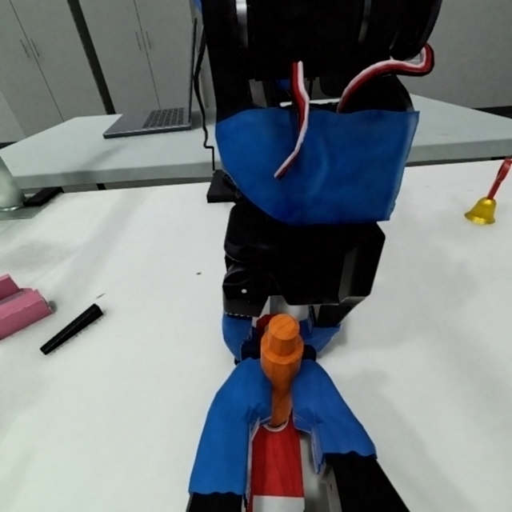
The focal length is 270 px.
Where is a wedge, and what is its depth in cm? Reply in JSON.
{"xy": [66, 334], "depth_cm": 19.5}
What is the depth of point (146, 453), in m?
0.139
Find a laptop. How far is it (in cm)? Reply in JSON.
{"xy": [157, 118], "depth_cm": 79.6}
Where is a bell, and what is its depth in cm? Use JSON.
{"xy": [484, 214], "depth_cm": 28.7}
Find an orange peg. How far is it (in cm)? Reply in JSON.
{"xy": [286, 345], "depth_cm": 8.7}
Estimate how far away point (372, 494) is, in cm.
7.0
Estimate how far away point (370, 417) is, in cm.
14.7
